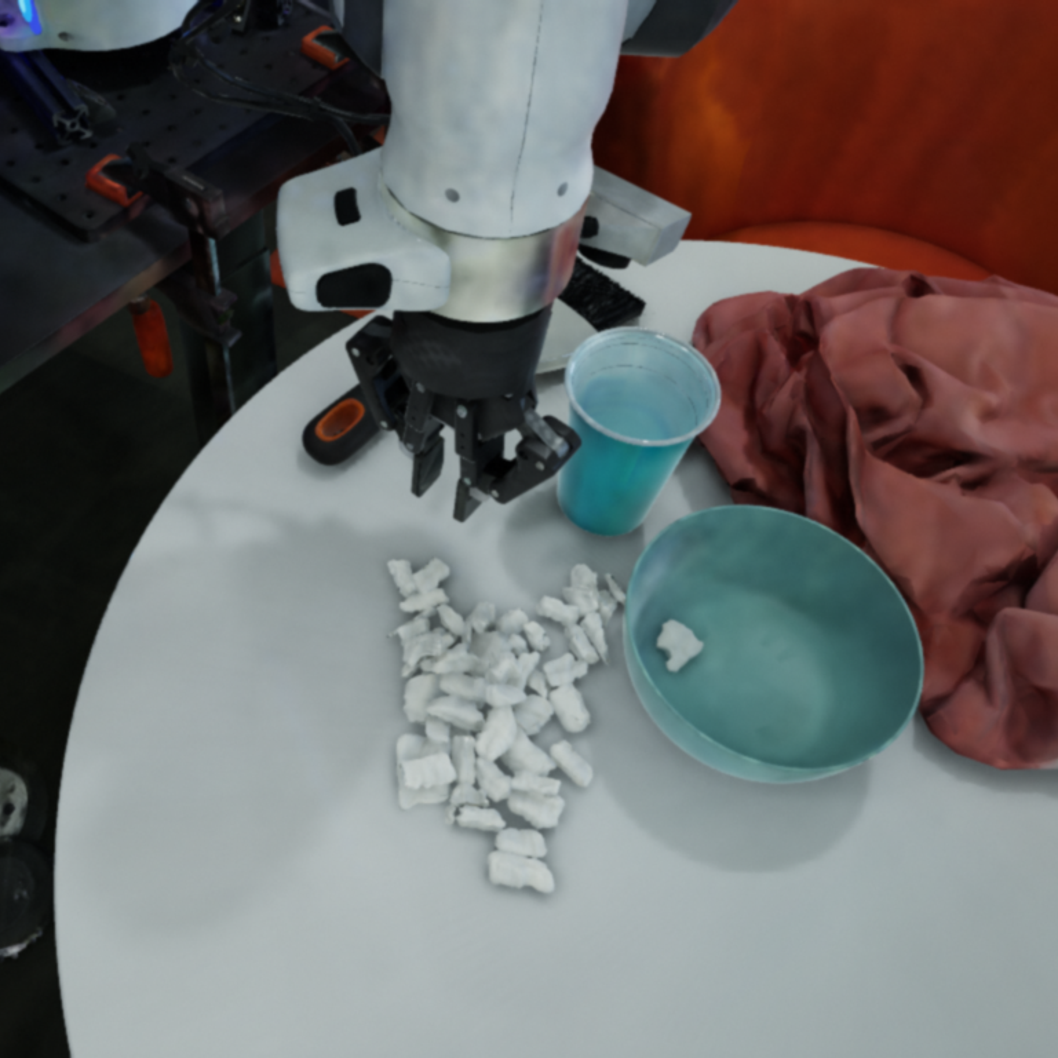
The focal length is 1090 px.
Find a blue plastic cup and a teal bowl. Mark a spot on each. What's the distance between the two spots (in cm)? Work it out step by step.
Blue plastic cup: pixel (633, 389), depth: about 70.6 cm
Teal bowl: pixel (770, 678), depth: about 67.3 cm
Difference in the image plane: about 20.0 cm
Depth difference = 70.6 - 67.3 = 3.3 cm
Distance = sqrt(difference in the image plane^2 + depth difference^2) = sqrt(20.0^2 + 3.3^2) = 20.3 cm
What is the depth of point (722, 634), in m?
0.688
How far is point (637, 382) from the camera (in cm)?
70.1
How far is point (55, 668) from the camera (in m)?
1.444
